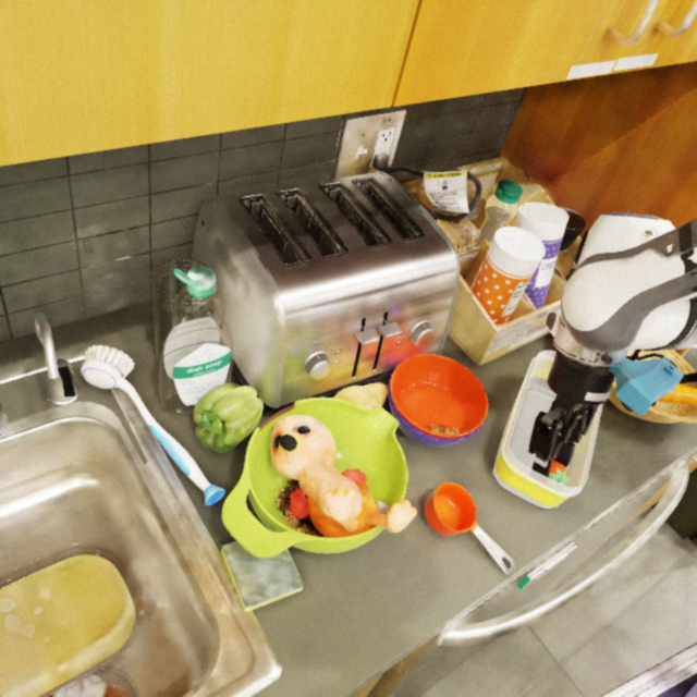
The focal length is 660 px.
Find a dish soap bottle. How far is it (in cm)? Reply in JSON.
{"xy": [200, 356], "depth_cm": 78.3}
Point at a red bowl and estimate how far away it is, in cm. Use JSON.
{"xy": [442, 386], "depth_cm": 97.3}
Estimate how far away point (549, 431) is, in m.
0.813
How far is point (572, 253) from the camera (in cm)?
117.3
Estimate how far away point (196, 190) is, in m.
0.894
